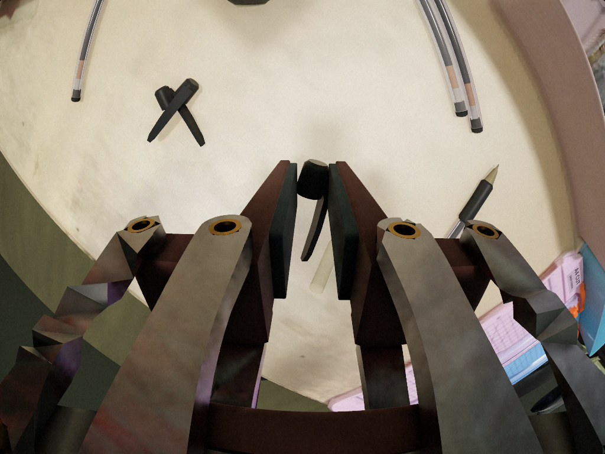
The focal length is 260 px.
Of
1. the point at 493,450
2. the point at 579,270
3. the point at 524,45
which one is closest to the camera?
the point at 493,450

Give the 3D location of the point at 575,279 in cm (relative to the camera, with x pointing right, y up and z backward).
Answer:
(34.4, -6.6, -19.3)

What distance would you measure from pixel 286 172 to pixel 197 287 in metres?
0.068

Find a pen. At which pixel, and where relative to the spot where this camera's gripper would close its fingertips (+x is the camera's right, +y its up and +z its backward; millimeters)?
[474,203], offset (121, 0, -52)

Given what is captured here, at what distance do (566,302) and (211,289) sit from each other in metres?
0.421

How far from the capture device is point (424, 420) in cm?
1.7

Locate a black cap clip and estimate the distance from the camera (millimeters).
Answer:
[186,116], 142 millimeters

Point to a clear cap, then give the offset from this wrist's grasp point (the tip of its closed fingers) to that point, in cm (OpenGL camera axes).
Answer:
(319,274), offset (0.8, -5.3, -8.4)

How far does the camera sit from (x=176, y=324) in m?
0.024

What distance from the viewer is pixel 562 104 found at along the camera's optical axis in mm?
106

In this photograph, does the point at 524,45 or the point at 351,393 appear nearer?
the point at 524,45

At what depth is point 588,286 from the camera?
0.611 feet

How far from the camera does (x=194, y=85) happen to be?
131 millimetres

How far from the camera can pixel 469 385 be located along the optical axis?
0.057ft

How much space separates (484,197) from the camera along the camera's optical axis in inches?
6.12

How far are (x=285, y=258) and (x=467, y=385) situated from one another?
0.159 feet

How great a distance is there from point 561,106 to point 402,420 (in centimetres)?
23.3

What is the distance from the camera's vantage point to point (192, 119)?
0.146 metres

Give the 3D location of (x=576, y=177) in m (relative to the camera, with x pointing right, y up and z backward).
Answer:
(0.251, 0.045, -0.140)

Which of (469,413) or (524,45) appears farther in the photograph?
(524,45)
